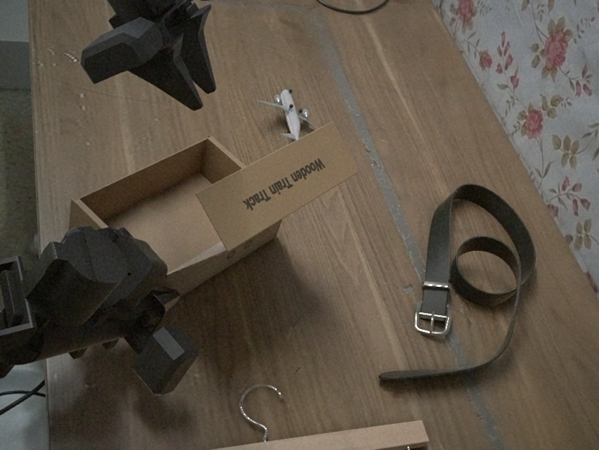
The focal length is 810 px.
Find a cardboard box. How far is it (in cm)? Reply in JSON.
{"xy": [205, 218], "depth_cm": 101.5}
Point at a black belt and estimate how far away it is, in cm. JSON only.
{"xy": [440, 278], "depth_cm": 105.7}
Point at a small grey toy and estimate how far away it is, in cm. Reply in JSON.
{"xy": [291, 117], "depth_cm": 115.5}
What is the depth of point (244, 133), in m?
1.148
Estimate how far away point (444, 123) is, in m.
1.313
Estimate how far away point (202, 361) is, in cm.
87.9
